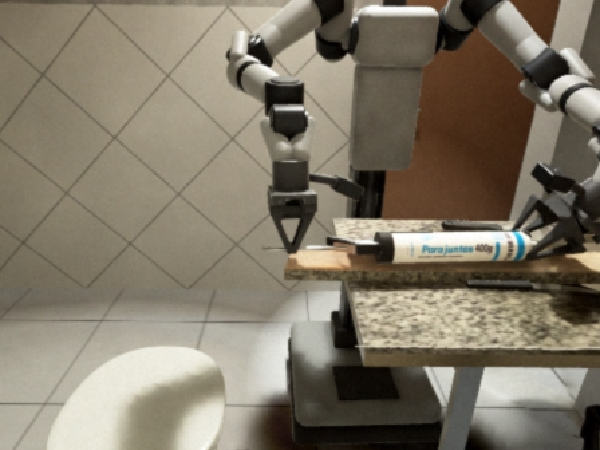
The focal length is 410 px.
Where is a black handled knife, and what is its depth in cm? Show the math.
Pixel: (486, 283)
Edge pixels: (465, 284), (585, 288)
Apparent size = √((585 - 465)² + (288 - 284)²) = 120 px
Physical size ≈ 18.5 cm
Distance = focal length × physical size / apparent size = 410 × 18.5 / 120 = 63.2 cm
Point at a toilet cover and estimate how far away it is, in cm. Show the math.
Pixel: (165, 413)
Edge pixels: (54, 419), (222, 419)
Apparent size = 222 - 54 = 168 px
Physical size ≈ 39.4 cm
Distance = focal length × physical size / apparent size = 410 × 39.4 / 168 = 96.2 cm
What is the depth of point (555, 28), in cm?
170.2
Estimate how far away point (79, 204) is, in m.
2.077
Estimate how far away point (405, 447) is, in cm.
138.8
